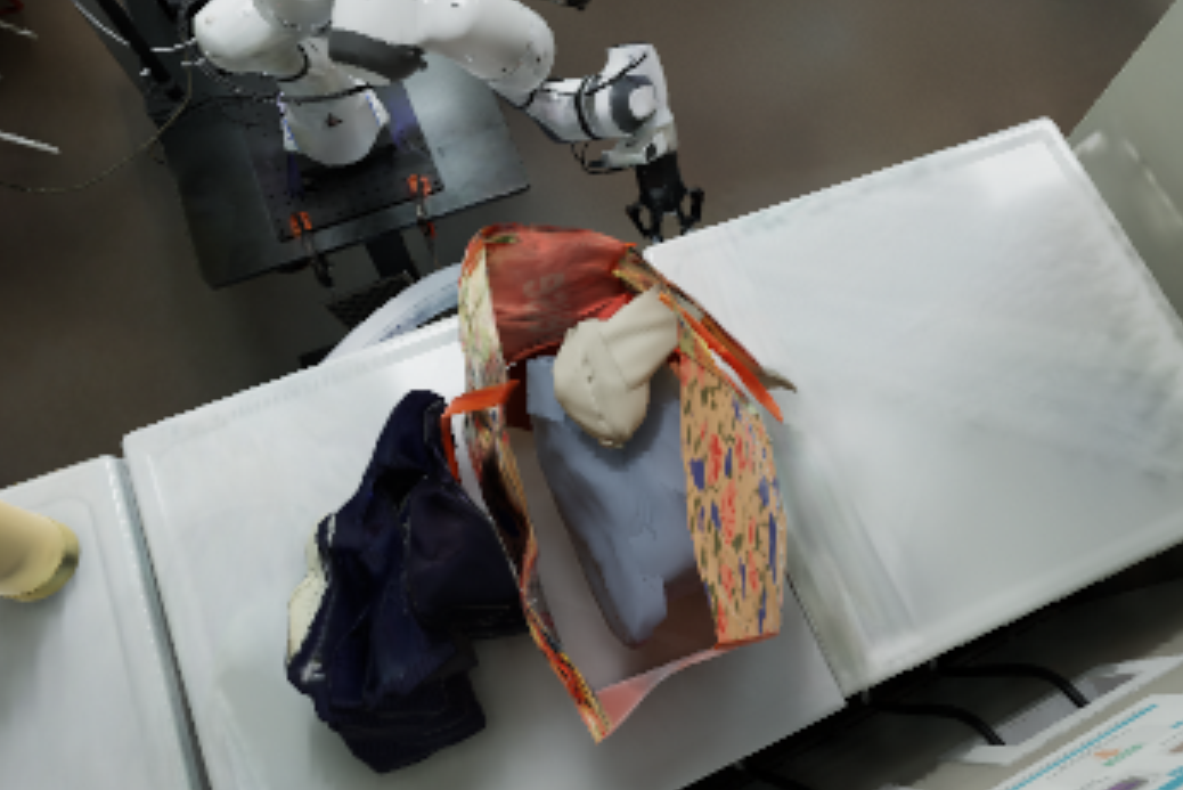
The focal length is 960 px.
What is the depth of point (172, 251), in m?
2.50
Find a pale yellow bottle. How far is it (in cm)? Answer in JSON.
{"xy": [35, 548], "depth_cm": 103.9}
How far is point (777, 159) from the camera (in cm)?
276.1
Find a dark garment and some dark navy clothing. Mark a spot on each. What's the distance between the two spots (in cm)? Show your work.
Dark garment: pixel (470, 593), depth ≈ 97.8 cm
Dark navy clothing: pixel (418, 709), depth ≈ 97.7 cm
Difference in the image plane ≈ 12.9 cm
Depth difference = 97.8 − 97.7 = 0.1 cm
Total distance = √(difference in the image plane² + depth difference²) = √(12.9² + 0.1²) = 12.9 cm
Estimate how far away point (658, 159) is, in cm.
157.2
